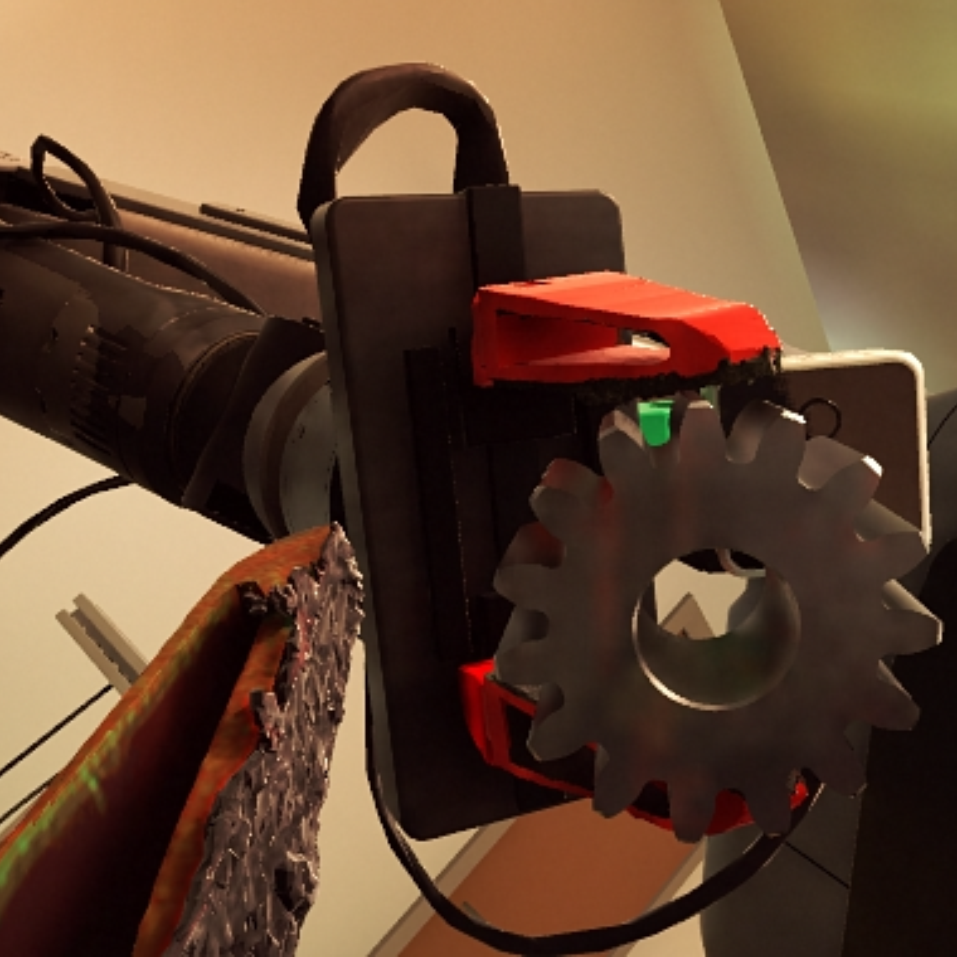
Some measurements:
Tell me the along-axis distance from the gripper's tips to pixel 114,318. Use centimetres.
23.7 cm
Quick check: pixel 16,290 or pixel 492,716, which is closer to the claw?
pixel 492,716
Right or left: which way to slide the gripper toward pixel 114,318?
left
